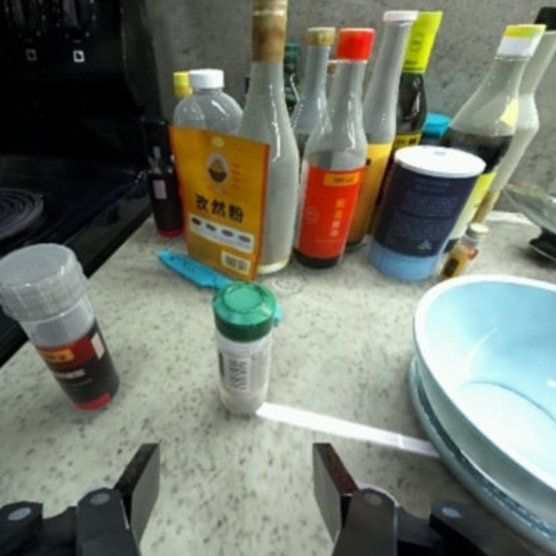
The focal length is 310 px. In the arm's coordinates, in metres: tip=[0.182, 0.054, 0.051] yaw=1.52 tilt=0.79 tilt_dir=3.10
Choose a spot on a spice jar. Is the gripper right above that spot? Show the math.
Spice jar: pixel (252, 381)
Spot straight below the gripper: (237, 522)
Offset right in the image ≈ 0.012 m
Offset up in the image ≈ 0.068 m
Image right, in the arm's axes = (cos(yaw), sin(yaw)) = (cos(1.52), sin(1.52)) = (0.051, 0.999)
Image up, in the arm's axes = (-sin(yaw), cos(yaw)) = (-0.999, 0.051)
Move = offset right × image right + offset up × image up = 0.012 × (0.051, 0.999) + 0.068 × (-0.999, 0.051) = (-0.067, 0.015) m
Goal = tip + move = (0.182, 0.054) + (-0.067, 0.015) = (0.115, 0.069) m
Length of the move = √((-0.067)² + 0.015²) = 0.069 m
Lined up (within 0.02 m)? 0.069 ≥ 0.02, so no
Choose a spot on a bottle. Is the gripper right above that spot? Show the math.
Bottle: pixel (325, 147)
Spot straight below the gripper: (237, 522)
Offset right in the image ≈ 0.092 m
Offset up in the image ≈ 0.268 m
Image right, in the arm's axes = (cos(yaw), sin(yaw)) = (cos(1.52), sin(1.52)) = (0.051, 0.999)
Image up, in the arm's axes = (-sin(yaw), cos(yaw)) = (-0.999, 0.051)
Move = offset right × image right + offset up × image up = 0.092 × (0.051, 0.999) + 0.268 × (-0.999, 0.051) = (-0.263, 0.106) m
Goal = tip + move = (0.182, 0.054) + (-0.263, 0.106) = (-0.081, 0.160) m
Length of the move = √((-0.263)² + 0.106²) = 0.284 m
Lined up (within 0.02 m)? 0.284 ≥ 0.02, so no
